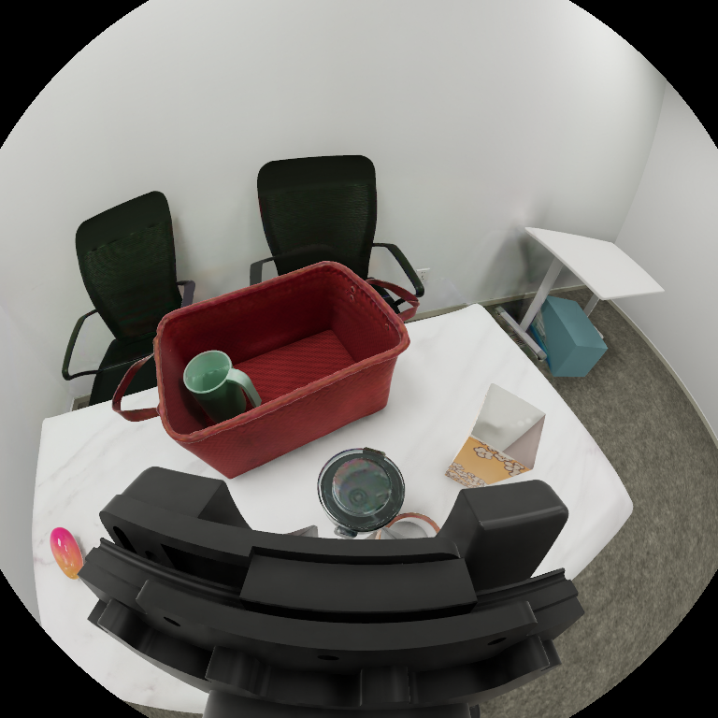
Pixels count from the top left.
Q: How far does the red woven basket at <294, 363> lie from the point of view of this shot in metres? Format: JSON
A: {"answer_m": 0.578}
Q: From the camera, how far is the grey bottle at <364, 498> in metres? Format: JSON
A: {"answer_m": 0.222}
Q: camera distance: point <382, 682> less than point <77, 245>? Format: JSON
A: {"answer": true}
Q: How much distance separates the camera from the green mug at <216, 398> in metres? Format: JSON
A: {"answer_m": 0.404}
